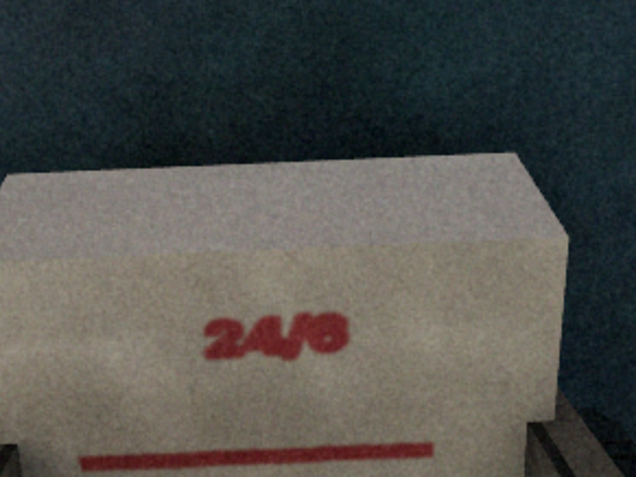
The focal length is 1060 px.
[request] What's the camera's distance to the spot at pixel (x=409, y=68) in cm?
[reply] The range from the camera to the spot at pixel (x=409, y=68) is 16.7 cm.
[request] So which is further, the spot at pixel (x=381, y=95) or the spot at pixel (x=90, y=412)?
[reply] Between the spot at pixel (x=381, y=95) and the spot at pixel (x=90, y=412), the more distant from the lens is the spot at pixel (x=381, y=95).
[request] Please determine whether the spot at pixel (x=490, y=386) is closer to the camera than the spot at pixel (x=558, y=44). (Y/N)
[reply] Y
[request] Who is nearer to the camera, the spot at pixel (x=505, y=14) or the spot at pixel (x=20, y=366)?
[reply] When the spot at pixel (x=505, y=14) and the spot at pixel (x=20, y=366) are compared by distance to the camera, the closer is the spot at pixel (x=20, y=366).
